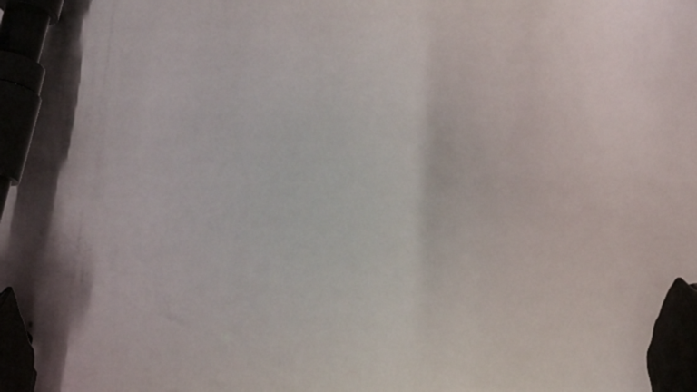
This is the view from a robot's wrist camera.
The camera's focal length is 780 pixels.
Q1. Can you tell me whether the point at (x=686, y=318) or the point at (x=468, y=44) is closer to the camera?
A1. The point at (x=686, y=318)

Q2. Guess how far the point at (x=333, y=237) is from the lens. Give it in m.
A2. 0.255 m

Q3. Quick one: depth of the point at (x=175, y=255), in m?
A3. 0.275 m

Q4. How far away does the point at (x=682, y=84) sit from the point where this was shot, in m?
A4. 0.227 m

